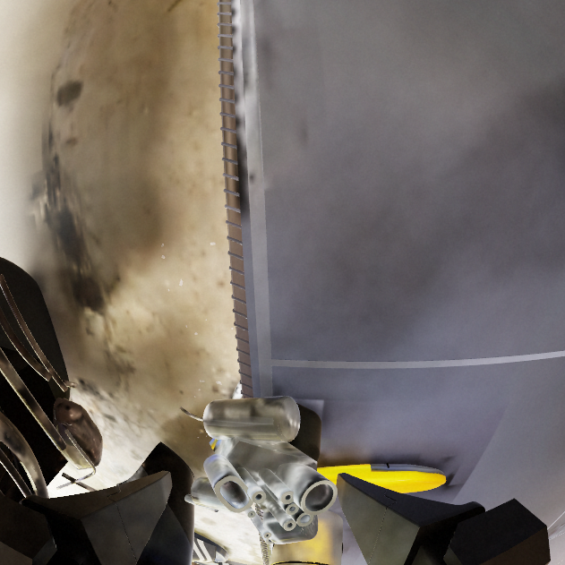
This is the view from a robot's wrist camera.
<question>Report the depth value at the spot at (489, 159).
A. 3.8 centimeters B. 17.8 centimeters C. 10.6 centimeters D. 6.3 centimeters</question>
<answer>C</answer>
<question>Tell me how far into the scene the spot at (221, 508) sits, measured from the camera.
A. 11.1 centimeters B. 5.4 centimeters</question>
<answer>A</answer>
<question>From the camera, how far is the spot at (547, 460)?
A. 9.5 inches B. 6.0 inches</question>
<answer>B</answer>
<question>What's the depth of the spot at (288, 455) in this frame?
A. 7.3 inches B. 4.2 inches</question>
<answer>B</answer>
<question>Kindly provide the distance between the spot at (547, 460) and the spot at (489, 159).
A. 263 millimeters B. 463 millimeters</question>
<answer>A</answer>
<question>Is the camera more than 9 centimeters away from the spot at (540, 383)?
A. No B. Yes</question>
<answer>B</answer>
